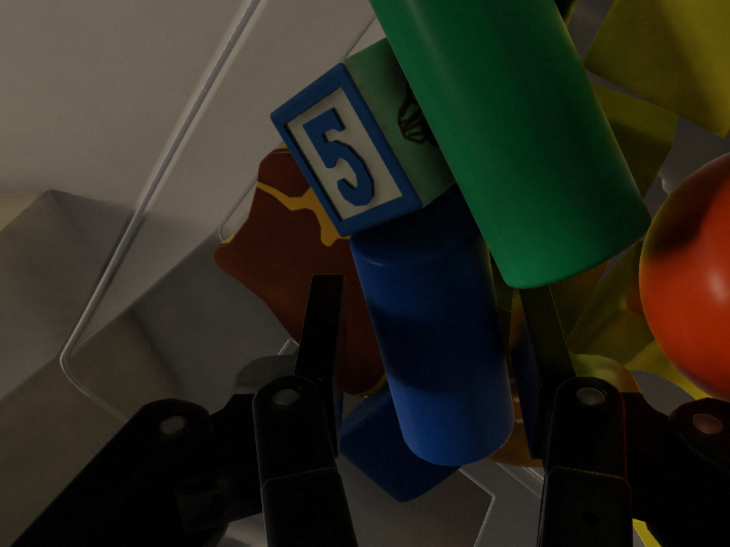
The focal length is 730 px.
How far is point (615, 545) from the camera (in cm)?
9.7
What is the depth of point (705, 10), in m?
0.12
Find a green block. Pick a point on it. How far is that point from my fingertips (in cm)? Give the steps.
Where the fingertips would meet: at (427, 306), depth ≈ 17.4 cm
Green block: at (481, 90), depth ≈ 11.7 cm
Forward = object depth − fingertip depth = 11.7 − 17.4 = -5.7 cm
Right of the fingertips ≈ 0.7 cm
Down from the fingertips ≈ -3.9 cm
Distance = √(forward² + right² + down²) = √((-5.7)² + 0.7² + (-3.9)²) = 6.9 cm
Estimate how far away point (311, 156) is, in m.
0.15
